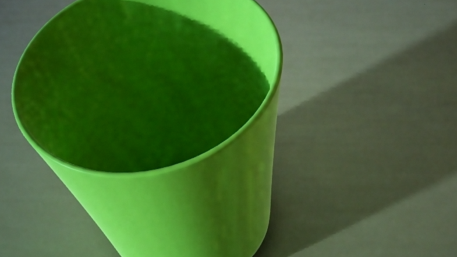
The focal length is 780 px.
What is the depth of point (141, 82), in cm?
26.7
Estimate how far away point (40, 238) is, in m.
0.291
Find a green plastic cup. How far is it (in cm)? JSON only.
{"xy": [180, 116], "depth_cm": 28.0}
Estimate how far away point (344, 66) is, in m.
0.322
